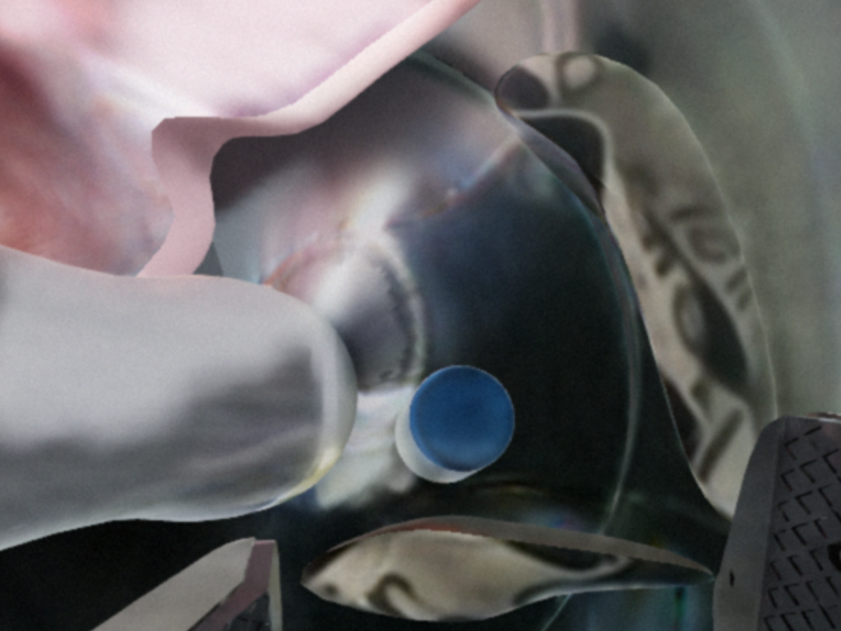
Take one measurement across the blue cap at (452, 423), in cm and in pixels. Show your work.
Physical size ≈ 3.8 cm
Edge pixels: (417, 388), (491, 462)
Apparent size = √((491 - 417)² + (462 - 388)²) = 105 px
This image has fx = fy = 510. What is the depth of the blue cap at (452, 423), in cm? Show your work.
Distance from the camera = focal length · physical size / apparent size = 510 · 3.8 / 105 = 18.5 cm
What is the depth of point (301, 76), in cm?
11.2
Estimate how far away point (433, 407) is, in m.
0.186
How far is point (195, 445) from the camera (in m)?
0.143
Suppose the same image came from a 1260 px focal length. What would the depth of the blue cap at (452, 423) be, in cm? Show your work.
Distance from the camera = focal length · physical size / apparent size = 1260 · 3.8 / 105 = 45.6 cm
